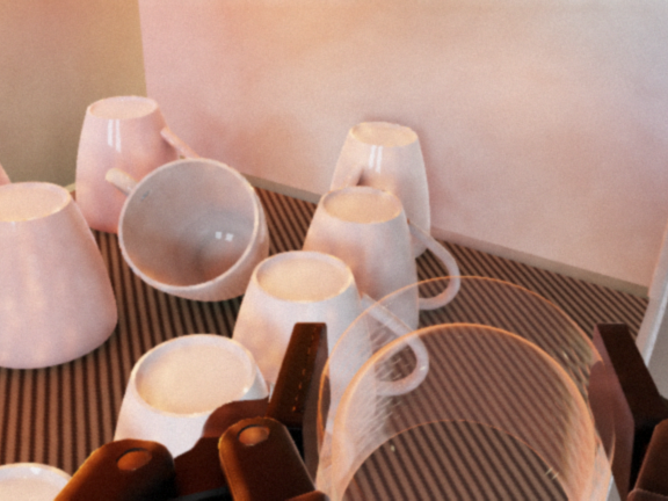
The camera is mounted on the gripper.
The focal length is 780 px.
### Straight-line distance, gripper fingertips to the white mug @ (202, 247)? No need to be exact. Spell it out.
thirty-five centimetres

